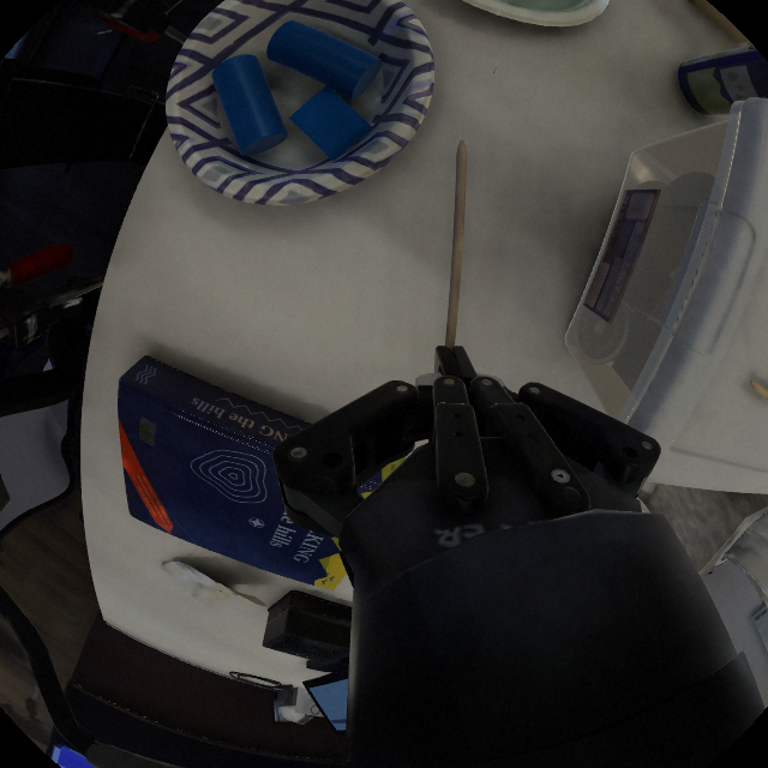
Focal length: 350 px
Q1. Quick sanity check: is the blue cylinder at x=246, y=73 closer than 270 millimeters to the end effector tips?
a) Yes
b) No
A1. a

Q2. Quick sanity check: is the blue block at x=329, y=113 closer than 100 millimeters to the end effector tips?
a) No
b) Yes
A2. a

